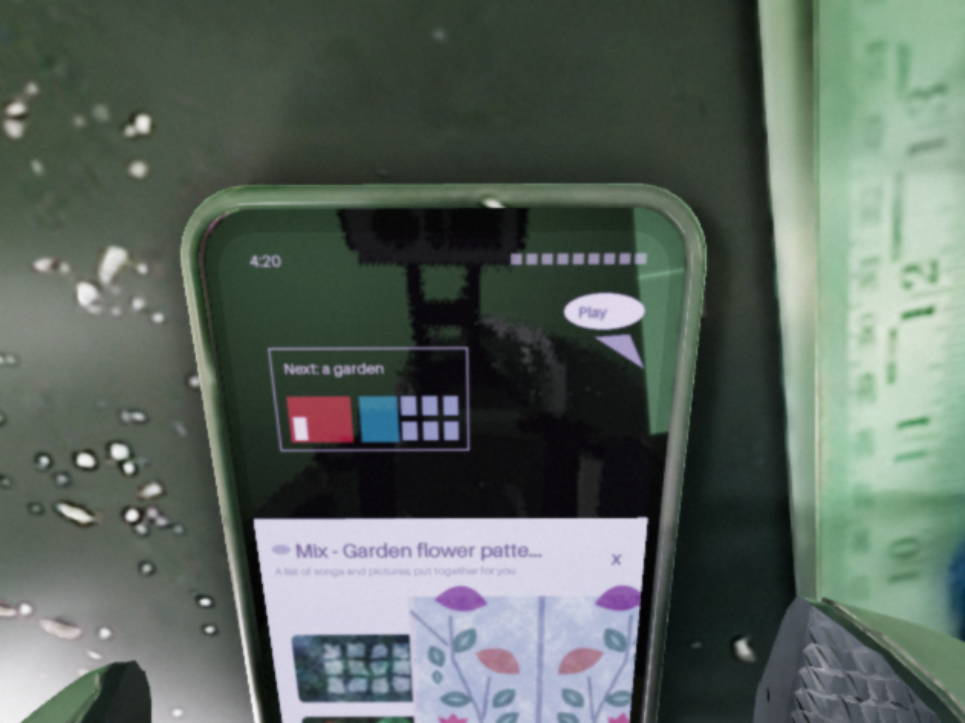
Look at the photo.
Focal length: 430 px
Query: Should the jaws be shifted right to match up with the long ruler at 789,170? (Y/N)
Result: Y.
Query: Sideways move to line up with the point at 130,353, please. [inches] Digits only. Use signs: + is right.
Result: -2.3
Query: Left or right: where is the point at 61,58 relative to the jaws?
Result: left
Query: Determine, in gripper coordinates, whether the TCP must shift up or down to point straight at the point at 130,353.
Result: up
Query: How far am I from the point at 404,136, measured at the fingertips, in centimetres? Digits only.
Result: 8.9
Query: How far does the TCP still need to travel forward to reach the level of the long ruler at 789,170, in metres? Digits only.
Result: 0.009
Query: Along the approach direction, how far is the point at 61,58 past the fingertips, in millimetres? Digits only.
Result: 12
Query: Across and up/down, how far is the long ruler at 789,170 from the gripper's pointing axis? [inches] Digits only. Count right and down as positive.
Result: (2.1, -3.2)
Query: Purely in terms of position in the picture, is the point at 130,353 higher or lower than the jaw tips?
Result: Higher.
